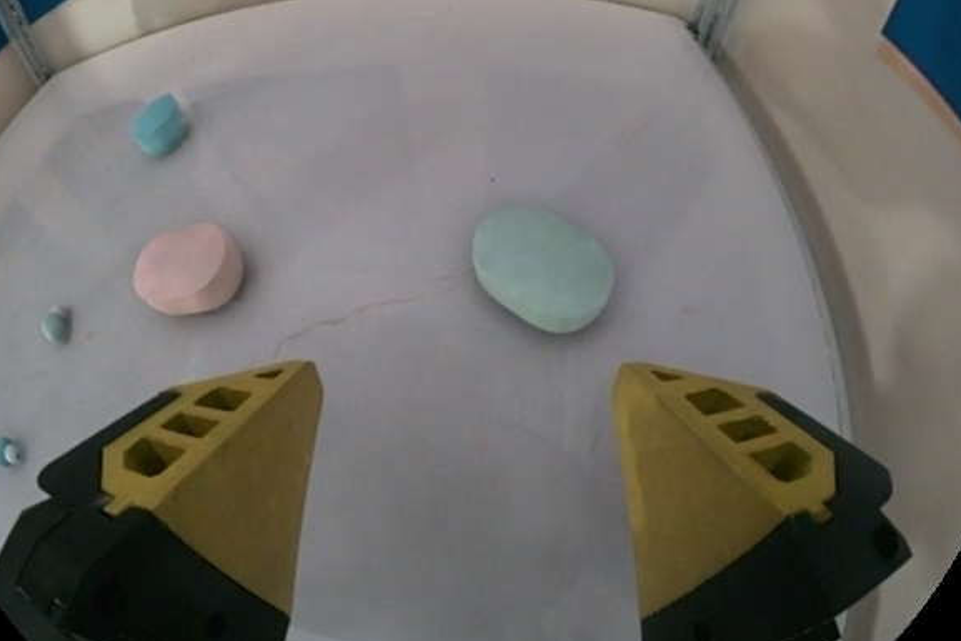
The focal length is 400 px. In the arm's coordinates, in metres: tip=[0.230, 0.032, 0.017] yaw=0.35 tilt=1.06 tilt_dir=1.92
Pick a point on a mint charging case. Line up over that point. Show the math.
Mint charging case: pixel (512, 255)
Going straight down, the gripper lands at: (467, 415)
Error right in the image: about 0.017 m
Error up in the image: about 0.056 m
Image right, in the arm's axes = (cos(yaw), sin(yaw)) = (cos(0.35), sin(0.35)) = (0.939, 0.343)
Image up, in the arm's axes = (-sin(yaw), cos(yaw)) = (-0.343, 0.939)
Move = error right * image right + error up * image up = 0.017 * (0.939, 0.343) + 0.056 * (-0.343, 0.939) = (-0.003, 0.058) m
Target = tip + move = (0.230, 0.032) + (-0.003, 0.058) = (0.227, 0.090) m
Length of the move = sqrt((-0.003)^2 + 0.058^2) = 0.058 m
Lined up before moving (within 0.02 m)? 0.058 >= 0.02, so no
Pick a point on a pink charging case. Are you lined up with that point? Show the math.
Pink charging case: pixel (192, 258)
Going straight down, the gripper lands at: (467, 415)
Error right in the image: about -0.125 m
Error up in the image: about 0.054 m
Image right, in the arm's axes = (cos(yaw), sin(yaw)) = (cos(0.35), sin(0.35)) = (0.939, 0.343)
Image up, in the arm's axes = (-sin(yaw), cos(yaw)) = (-0.343, 0.939)
Move = error right * image right + error up * image up = -0.125 * (0.939, 0.343) + 0.054 * (-0.343, 0.939) = (-0.136, 0.008) m
Target = tip + move = (0.230, 0.032) + (-0.136, 0.008) = (0.094, 0.040) m
Length of the move = sqrt((-0.136)^2 + 0.008^2) = 0.136 m
Lined up (within 0.02 m)? 0.136 >= 0.02, so no
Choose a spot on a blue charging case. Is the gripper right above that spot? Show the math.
Blue charging case: pixel (160, 124)
Going straight down, the gripper lands at: (467, 415)
Error right in the image: about -0.222 m
Error up in the image: about 0.173 m
Image right, in the arm's axes = (cos(yaw), sin(yaw)) = (cos(0.35), sin(0.35)) = (0.939, 0.343)
Image up, in the arm's axes = (-sin(yaw), cos(yaw)) = (-0.343, 0.939)
Move = error right * image right + error up * image up = -0.222 * (0.939, 0.343) + 0.173 * (-0.343, 0.939) = (-0.268, 0.086) m
Target = tip + move = (0.230, 0.032) + (-0.268, 0.086) = (-0.038, 0.118) m
Length of the move = sqrt((-0.268)^2 + 0.086^2) = 0.281 m
Lined up (within 0.02 m)? 0.281 >= 0.02, so no
